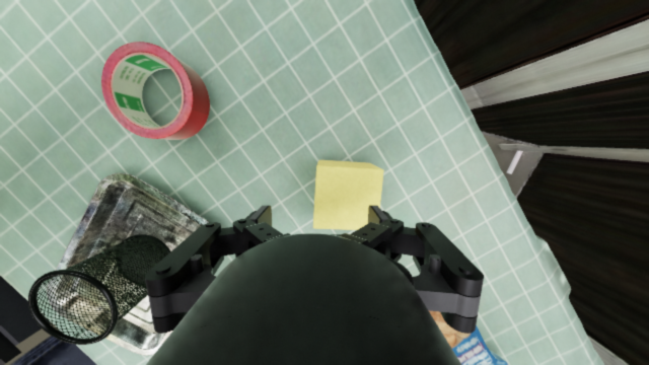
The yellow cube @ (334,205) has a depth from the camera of 23 centimetres.
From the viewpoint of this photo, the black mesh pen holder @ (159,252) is 31 centimetres away.
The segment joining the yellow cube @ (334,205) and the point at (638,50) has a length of 38 centimetres.
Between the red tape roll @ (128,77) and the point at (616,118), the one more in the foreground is the red tape roll @ (128,77).
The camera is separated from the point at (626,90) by 30 centimetres.
